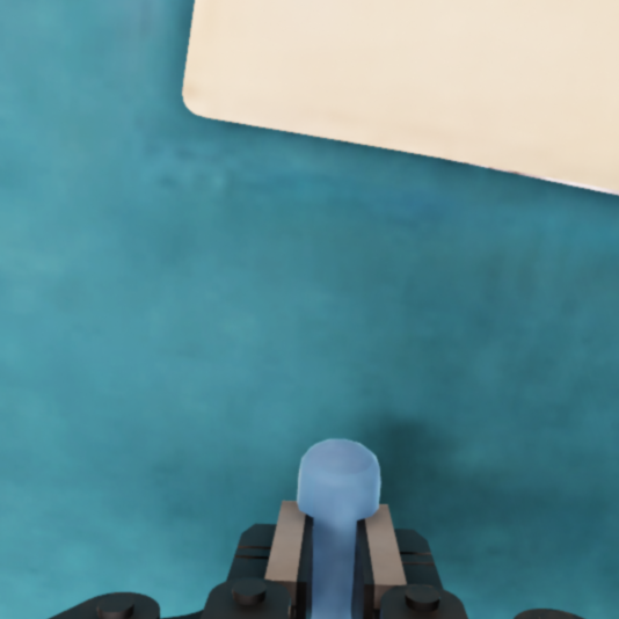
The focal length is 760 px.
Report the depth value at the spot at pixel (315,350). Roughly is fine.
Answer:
approx. 0.17 meters
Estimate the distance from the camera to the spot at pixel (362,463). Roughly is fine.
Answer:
approx. 0.14 meters
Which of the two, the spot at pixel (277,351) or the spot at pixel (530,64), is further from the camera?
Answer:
the spot at pixel (277,351)
